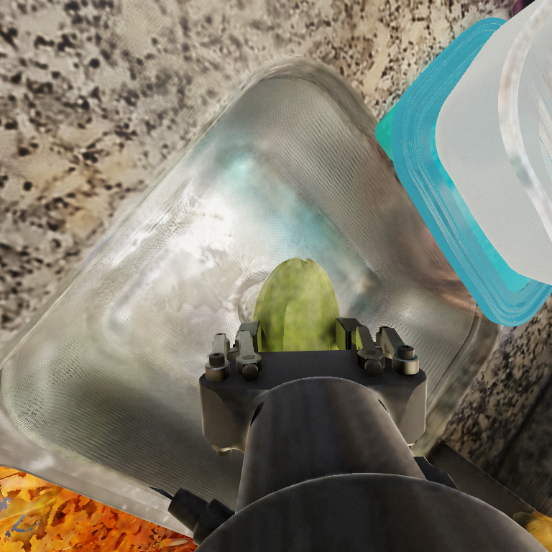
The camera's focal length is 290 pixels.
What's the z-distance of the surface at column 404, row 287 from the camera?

~0.400 m

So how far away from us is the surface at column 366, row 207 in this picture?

~0.318 m

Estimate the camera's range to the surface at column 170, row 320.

~0.346 m

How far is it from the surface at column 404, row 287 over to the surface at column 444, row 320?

~0.072 m

